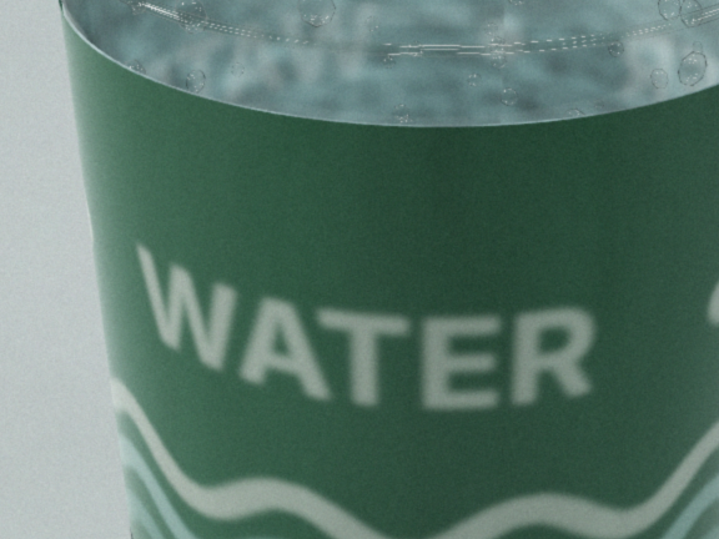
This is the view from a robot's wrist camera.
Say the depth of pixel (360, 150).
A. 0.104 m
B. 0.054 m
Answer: A.
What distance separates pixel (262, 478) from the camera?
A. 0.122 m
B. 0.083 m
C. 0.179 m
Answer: A.
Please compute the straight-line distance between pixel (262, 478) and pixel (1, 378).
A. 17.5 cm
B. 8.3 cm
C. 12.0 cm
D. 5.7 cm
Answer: A.
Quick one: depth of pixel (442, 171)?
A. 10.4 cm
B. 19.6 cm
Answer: A.
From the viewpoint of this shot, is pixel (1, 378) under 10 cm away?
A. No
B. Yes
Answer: A.
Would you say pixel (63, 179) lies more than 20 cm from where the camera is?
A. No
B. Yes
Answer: B.
